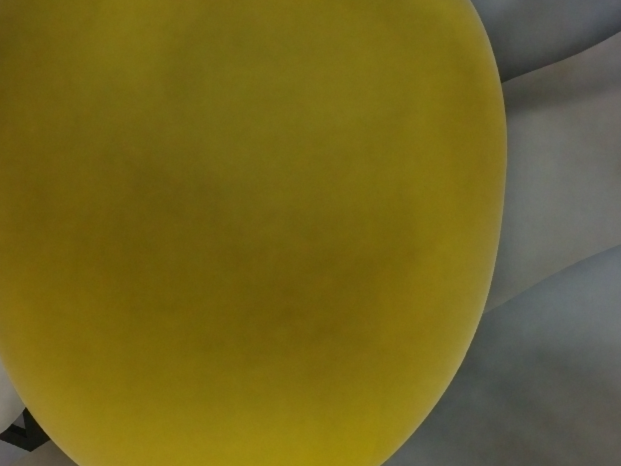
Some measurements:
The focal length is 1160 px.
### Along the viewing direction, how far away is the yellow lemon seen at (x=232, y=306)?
4.3 inches

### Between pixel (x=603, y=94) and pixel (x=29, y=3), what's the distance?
2.5 inches

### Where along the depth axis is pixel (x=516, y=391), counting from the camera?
7.4 inches

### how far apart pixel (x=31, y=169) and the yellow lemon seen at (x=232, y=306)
0.9 inches

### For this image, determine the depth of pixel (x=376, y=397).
4.9 inches

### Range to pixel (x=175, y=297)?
4.3 inches

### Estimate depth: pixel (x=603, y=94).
5.2 inches

